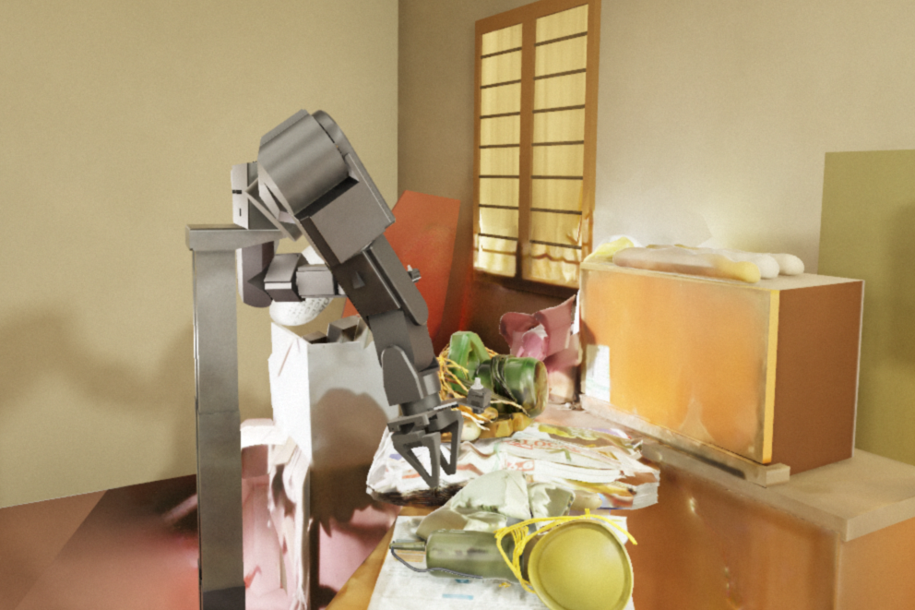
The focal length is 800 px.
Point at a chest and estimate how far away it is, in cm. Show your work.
Location: (699, 369)
Edges: (579, 342), (858, 372)
Span in the image = √((858 − 579)² + (372 − 342)²) = 281 px
True span ≈ 61.0 cm
Depth = focal length × true span / span in the image = 800 × 61.0 / 281 = 173.7 cm
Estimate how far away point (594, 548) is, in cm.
111.2
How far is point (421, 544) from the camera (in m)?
1.228
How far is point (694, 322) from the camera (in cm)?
165.1
